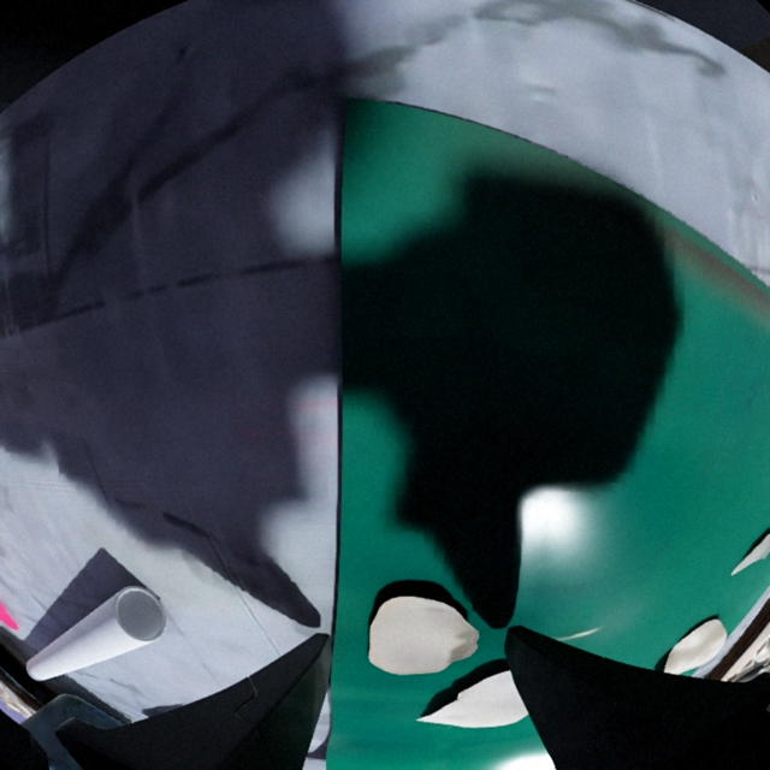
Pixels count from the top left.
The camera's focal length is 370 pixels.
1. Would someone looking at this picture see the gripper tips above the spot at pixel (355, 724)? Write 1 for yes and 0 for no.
1
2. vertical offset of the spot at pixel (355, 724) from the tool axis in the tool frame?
down by 8.5 centimeters
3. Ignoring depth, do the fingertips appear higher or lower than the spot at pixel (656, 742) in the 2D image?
higher
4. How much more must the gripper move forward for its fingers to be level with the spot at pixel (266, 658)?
~1.2 centimeters
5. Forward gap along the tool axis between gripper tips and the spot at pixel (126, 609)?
~0.5 centimeters
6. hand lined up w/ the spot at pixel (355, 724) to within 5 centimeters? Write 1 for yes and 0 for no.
0
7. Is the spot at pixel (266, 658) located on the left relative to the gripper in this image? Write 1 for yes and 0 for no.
1
